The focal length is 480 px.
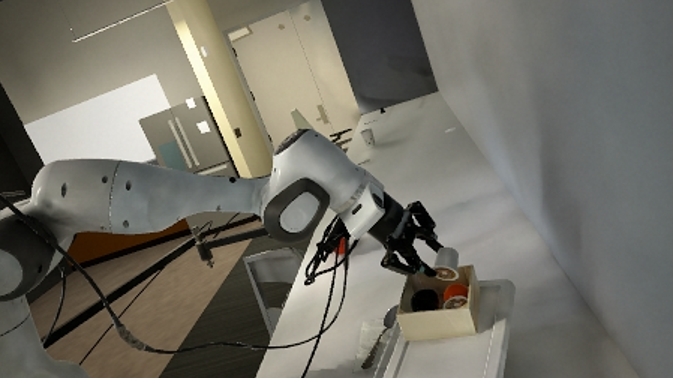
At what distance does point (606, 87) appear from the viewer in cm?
52.6

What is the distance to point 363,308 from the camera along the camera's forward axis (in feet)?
4.186

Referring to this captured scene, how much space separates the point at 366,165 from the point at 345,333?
1.603 m

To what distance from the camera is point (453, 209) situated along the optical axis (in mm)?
1679

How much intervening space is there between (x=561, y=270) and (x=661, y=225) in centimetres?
65.7

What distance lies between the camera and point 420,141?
109.80 inches

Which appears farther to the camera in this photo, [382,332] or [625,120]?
[382,332]

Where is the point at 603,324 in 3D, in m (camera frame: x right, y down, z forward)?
(0.503, 0.256, 0.892)

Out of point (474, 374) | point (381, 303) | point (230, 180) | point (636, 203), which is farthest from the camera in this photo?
point (381, 303)

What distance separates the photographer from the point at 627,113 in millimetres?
493

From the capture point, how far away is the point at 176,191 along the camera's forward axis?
733mm

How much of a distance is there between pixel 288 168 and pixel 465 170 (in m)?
1.424

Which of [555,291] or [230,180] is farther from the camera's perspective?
[555,291]

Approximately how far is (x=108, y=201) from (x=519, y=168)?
1.013 metres

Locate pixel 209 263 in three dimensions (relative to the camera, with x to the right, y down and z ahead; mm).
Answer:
(-366, 213, 1392)

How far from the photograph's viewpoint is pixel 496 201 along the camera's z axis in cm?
160.4

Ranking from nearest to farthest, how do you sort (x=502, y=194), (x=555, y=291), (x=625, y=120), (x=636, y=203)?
(x=625, y=120), (x=636, y=203), (x=555, y=291), (x=502, y=194)

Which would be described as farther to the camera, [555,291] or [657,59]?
[555,291]

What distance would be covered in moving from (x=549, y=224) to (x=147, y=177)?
0.877m

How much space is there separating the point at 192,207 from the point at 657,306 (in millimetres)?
679

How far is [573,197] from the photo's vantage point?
816 mm

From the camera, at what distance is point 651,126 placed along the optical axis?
0.449 meters

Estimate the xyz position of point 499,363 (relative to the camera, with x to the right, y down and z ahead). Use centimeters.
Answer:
(25.0, 26.7, 72.8)
